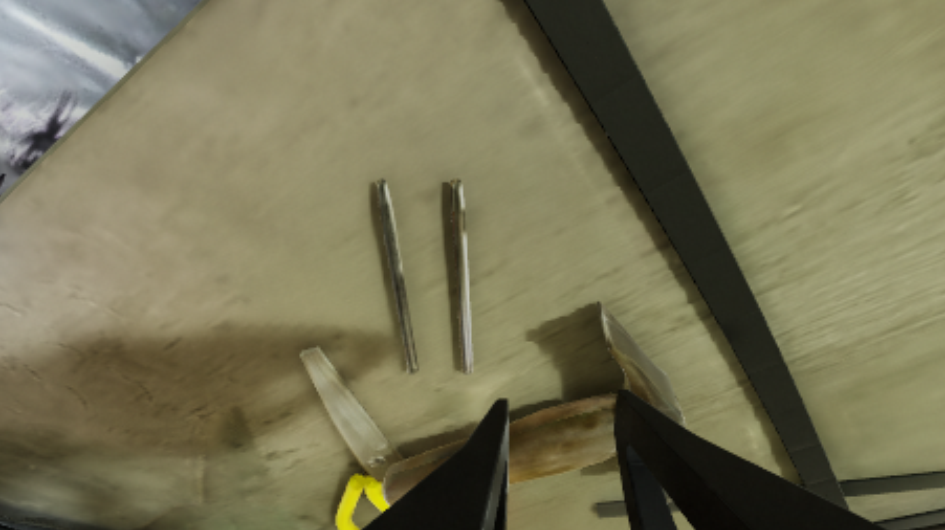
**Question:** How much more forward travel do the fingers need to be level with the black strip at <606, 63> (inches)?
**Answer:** 1.6 inches ahead.

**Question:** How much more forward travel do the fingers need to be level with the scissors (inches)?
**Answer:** 3.5 inches ahead.

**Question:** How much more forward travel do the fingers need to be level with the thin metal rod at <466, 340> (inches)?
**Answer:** 2.8 inches ahead.

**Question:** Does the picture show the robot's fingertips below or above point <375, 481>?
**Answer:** The robot's fingertips appear above point <375, 481> in the picture.

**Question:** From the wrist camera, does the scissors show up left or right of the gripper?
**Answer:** Easy: left.

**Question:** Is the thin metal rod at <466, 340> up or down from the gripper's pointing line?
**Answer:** Move the gripper down.

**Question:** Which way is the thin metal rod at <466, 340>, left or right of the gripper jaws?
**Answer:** Confirmed: left.

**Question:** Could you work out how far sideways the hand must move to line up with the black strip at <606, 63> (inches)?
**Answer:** Probably 0.5 inches right.

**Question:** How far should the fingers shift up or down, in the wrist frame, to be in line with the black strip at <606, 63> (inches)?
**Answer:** That's 3.4 inches up, gripper frame.

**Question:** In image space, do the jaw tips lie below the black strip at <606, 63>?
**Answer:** Yes.

